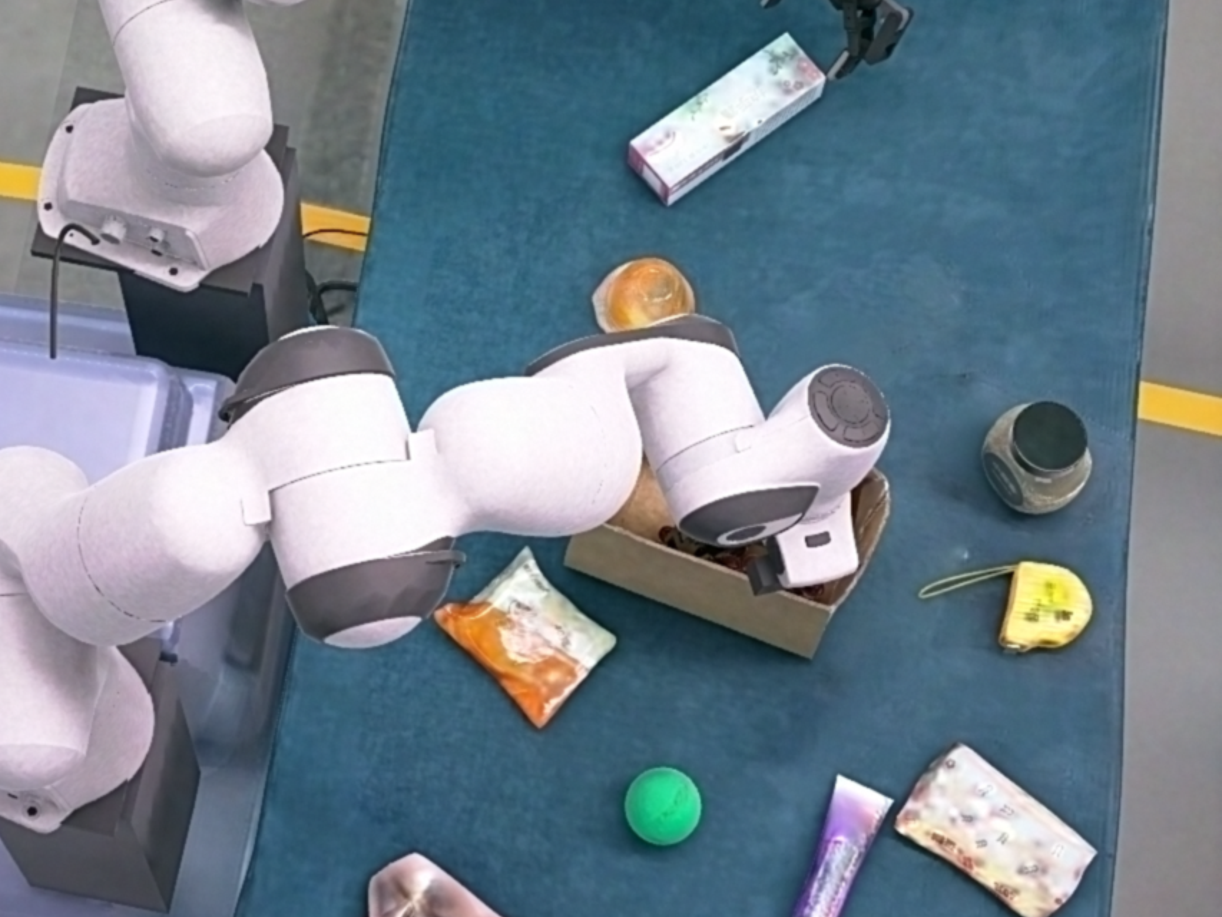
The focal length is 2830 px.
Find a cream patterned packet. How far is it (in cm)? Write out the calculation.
Location: (1027, 874)
Edges: (919, 780), (1075, 886)
Span in the image = sqrt((1075 - 919)^2 + (886 - 780)^2) = 189 px
Physical span ≈ 15.3 cm
Depth = focal length * physical span / span in the image = 2830 * 15.3 / 189 = 229.1 cm
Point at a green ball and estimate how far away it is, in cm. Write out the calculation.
Location: (661, 794)
Edges: (624, 806), (700, 806)
Span in the image = 700 - 624 = 76 px
Physical span ≈ 6.2 cm
Depth = focal length * physical span / span in the image = 2830 * 6.2 / 76 = 230.9 cm
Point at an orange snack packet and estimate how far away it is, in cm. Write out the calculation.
Location: (522, 646)
Edges: (485, 587), (578, 684)
Span in the image = sqrt((578 - 485)^2 + (684 - 587)^2) = 134 px
Physical span ≈ 11.5 cm
Depth = focal length * physical span / span in the image = 2830 * 11.5 / 134 = 242.9 cm
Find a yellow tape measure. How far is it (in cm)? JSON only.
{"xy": [1030, 618], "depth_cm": 244.2}
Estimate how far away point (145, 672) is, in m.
2.42
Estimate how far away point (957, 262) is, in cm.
261.0
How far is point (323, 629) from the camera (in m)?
1.87
